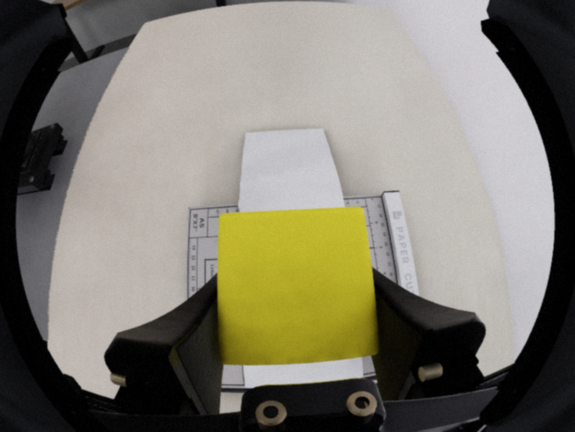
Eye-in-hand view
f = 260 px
The range from the camera to the yellow cube located at [313, 274] is 10 centimetres.
The distance from the camera to the spot at [469, 256] is 28 centimetres.
Between the spot at [22, 148] and the spot at [303, 377], the lens is nearest to the spot at [22, 148].
Measured in 3D, the distance from the spot at [147, 40] to the yellow cube located at [313, 274] is 65 centimetres.
The spot at [406, 229] appears at a camera distance of 24 centimetres.
